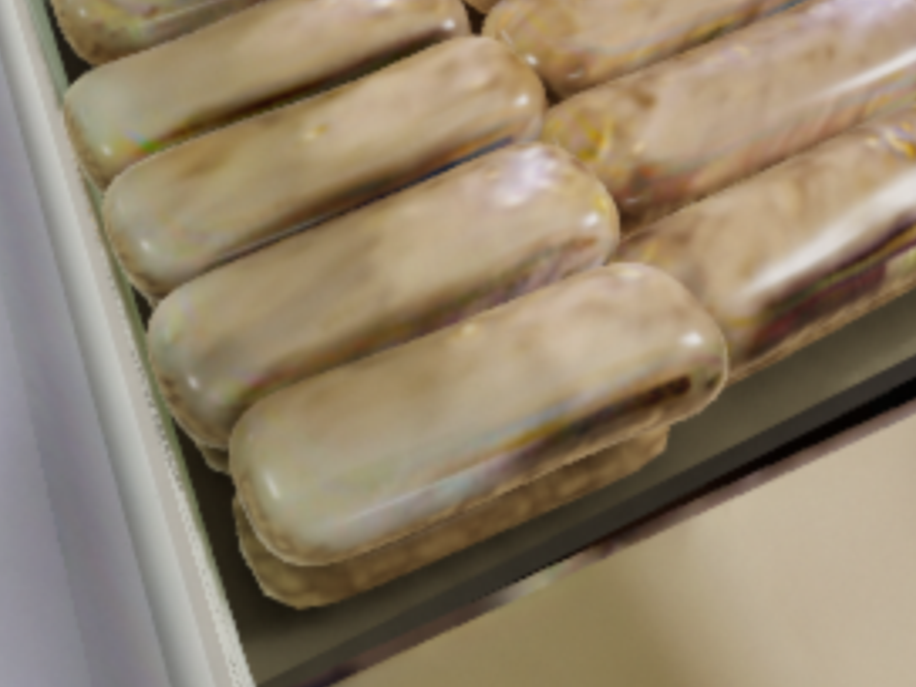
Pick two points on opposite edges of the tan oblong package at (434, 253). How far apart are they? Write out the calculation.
Actual size ≈ 14.3 cm
Opposite edges: (158, 387), (595, 177)
Size in the image = √((595 − 158)² + (387 − 177)²) = 485 px
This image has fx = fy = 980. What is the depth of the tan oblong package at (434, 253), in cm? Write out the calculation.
Depth = focal length × actual size ÷ size in the image = 980 × 14.3 ÷ 485 = 28.9 cm
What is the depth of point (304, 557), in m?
0.248
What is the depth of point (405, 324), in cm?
27.6
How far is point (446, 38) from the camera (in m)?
0.344
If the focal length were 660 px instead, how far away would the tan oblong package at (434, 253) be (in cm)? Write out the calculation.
Depth = focal length × actual size ÷ size in the image = 660 × 14.3 ÷ 485 = 19.5 cm
